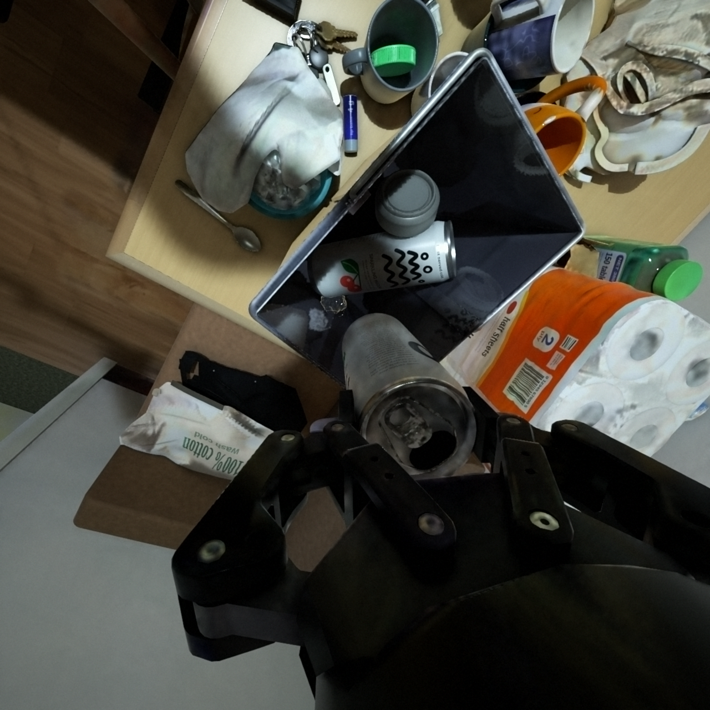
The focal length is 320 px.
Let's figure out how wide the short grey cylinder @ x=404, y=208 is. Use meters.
About 0.056 m
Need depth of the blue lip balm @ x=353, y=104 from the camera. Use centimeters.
About 46.2 cm
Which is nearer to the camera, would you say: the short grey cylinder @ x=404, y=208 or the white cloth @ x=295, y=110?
The short grey cylinder
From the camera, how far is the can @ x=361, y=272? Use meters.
About 0.324 m
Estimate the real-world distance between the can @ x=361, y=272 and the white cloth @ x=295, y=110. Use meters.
About 0.228 m
